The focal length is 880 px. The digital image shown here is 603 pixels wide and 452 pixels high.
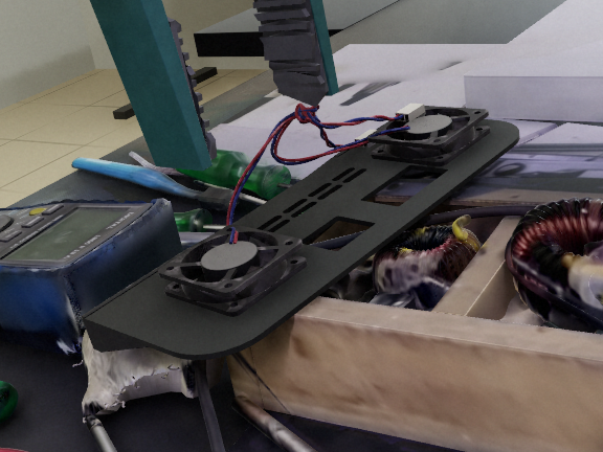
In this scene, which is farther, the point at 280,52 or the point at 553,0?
the point at 553,0

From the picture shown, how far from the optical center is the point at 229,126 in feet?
2.115

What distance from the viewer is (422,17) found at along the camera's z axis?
35.72 inches

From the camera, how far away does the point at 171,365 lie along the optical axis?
33.7 cm

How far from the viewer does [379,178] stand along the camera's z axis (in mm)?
384

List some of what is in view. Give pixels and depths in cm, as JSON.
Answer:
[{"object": "ring transformer", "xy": [592, 269], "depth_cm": 28.3}, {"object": "black panel", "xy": [258, 288], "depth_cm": 31.0}]

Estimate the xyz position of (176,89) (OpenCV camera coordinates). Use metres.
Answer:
(-0.037, -0.040, 0.256)

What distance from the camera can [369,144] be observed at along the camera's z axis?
1.375 feet

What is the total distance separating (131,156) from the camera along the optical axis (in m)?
0.630

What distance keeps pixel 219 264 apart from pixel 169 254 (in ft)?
0.351

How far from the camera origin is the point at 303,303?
0.303m

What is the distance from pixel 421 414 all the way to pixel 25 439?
157 mm

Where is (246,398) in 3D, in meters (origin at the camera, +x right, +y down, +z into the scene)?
(-0.021, 0.066, 0.330)

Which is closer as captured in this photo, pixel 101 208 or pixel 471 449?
pixel 471 449

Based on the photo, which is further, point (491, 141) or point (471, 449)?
point (491, 141)

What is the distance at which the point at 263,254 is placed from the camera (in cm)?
32.5

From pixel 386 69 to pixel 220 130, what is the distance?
158mm

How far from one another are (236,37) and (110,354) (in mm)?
704
